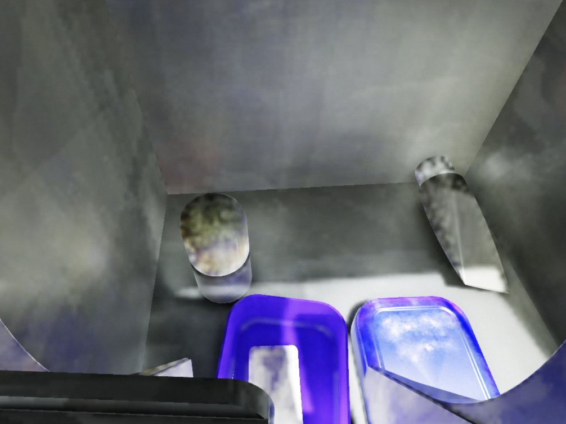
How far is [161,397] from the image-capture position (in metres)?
0.04

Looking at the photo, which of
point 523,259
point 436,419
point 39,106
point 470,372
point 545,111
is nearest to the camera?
point 436,419

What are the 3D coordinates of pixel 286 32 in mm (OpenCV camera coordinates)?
(2, -95, 195)

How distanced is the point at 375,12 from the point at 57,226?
0.584 feet

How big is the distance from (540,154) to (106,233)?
23.9 cm

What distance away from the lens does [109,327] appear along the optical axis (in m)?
0.16

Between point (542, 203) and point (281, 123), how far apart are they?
6.44 inches

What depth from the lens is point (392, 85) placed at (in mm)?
225

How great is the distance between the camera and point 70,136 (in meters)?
0.13

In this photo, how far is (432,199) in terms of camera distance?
0.26 meters

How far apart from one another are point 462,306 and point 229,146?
0.18 metres

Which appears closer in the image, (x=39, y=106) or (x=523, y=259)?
(x=39, y=106)

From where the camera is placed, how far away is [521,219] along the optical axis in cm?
23.5

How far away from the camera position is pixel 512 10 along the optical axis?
0.646 ft

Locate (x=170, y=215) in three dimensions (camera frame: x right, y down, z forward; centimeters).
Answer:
(-8.2, 0.3, 26.7)

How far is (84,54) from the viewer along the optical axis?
0.15 meters

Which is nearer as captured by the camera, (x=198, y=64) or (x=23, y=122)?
(x=23, y=122)

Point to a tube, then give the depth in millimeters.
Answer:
[458,216], 241 millimeters
